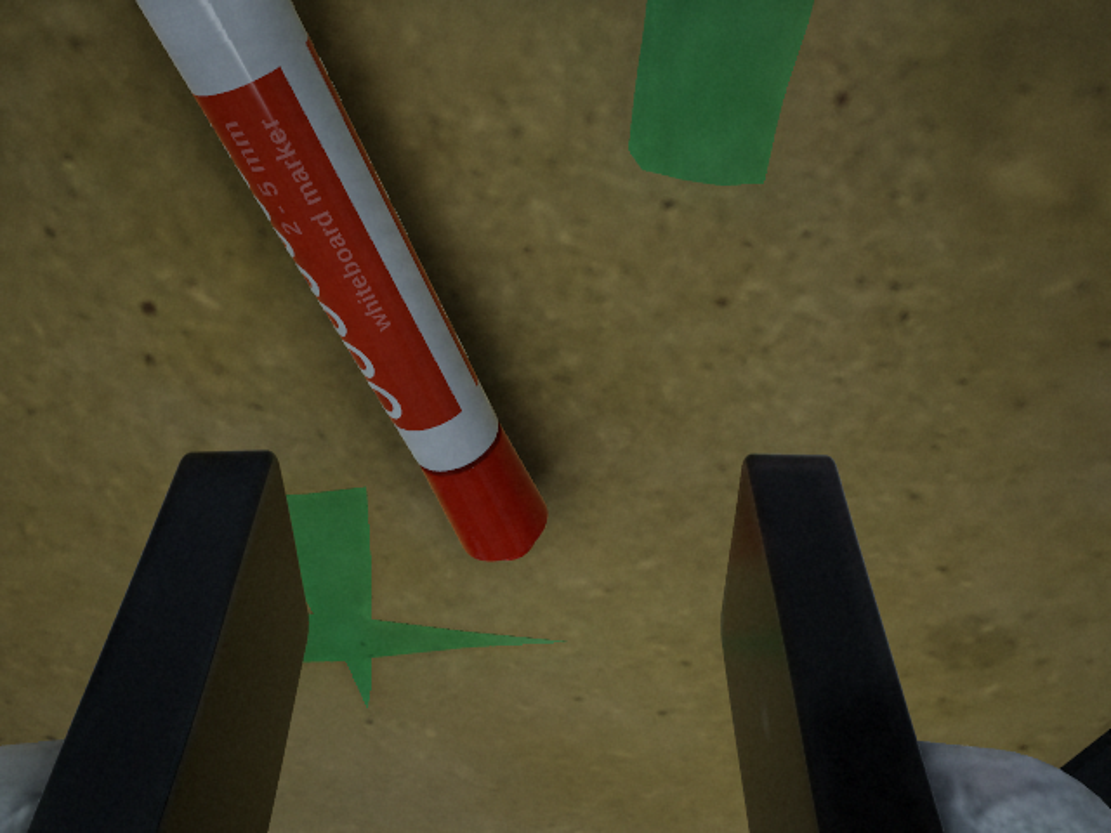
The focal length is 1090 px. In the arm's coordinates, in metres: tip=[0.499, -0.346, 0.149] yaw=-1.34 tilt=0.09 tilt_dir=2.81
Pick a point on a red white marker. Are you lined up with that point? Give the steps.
Red white marker: pixel (250, 101)
Going straight down, the gripper lands at: (558, 79)
Gap right in the picture ≈ -0.040 m
Gap up in the picture ≈ 0.004 m
Picture right, in the arm's axes = (cos(yaw), sin(yaw)) = (cos(-1.34), sin(-1.34)) = (0.229, -0.973)
Picture up, in the arm's axes = (-sin(yaw), cos(yaw)) = (0.973, 0.229)
Move = gap right × picture right + gap up × picture up = -0.040 × (0.229, -0.973) + 0.004 × (0.973, 0.229) = (-0.005, 0.040) m
Goal = tip + move = (0.499, -0.346) + (-0.005, 0.040) = (0.494, -0.306) m
Length of the move = √((-0.005)² + 0.040²) = 0.040 m
Lined up (within 0.02 m)? 0.040 ≥ 0.02, so no
